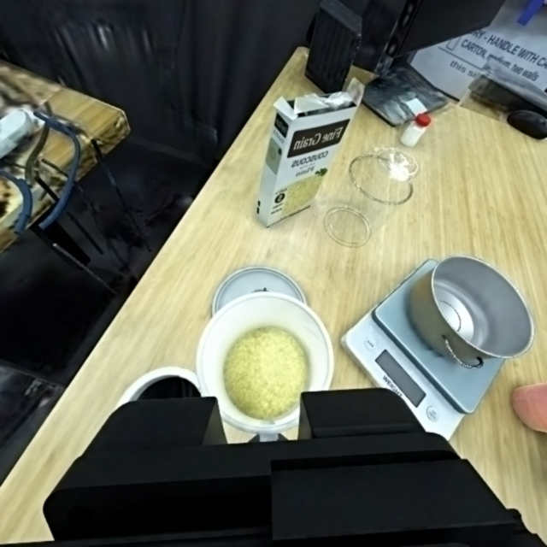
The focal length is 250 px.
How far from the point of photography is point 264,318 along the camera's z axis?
0.594 ft

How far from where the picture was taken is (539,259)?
17.98 inches

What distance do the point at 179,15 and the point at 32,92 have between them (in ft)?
2.479

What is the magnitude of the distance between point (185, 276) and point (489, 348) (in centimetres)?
38.3

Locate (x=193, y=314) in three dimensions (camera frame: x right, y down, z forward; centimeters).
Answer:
(-9.5, 4.8, 29.8)

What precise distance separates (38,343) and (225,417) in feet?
3.913

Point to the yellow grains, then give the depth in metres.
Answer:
[255,388], 0.173 metres

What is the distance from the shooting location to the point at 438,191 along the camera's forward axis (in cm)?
49.5

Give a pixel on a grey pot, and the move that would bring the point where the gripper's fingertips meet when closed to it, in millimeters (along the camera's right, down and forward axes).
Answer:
[448, 314], offset (231, -42, 186)

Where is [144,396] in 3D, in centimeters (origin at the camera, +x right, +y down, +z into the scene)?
(-47.3, 44.8, 91.7)

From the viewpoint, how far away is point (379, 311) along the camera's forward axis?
0.312 m

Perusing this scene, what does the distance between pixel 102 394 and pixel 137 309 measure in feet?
0.290

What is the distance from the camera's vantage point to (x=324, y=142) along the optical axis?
292mm

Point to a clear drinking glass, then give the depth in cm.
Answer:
(371, 202), 30.3 cm

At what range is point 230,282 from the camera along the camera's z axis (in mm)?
321

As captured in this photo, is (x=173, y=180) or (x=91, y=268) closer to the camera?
(x=91, y=268)

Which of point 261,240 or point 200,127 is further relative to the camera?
point 200,127

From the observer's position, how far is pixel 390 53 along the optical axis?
1.409 ft

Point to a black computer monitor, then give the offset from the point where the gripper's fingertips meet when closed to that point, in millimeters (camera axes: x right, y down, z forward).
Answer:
(449,17), offset (324, -560, 315)

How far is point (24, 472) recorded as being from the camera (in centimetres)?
21.2

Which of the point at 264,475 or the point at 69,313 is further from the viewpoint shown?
the point at 69,313
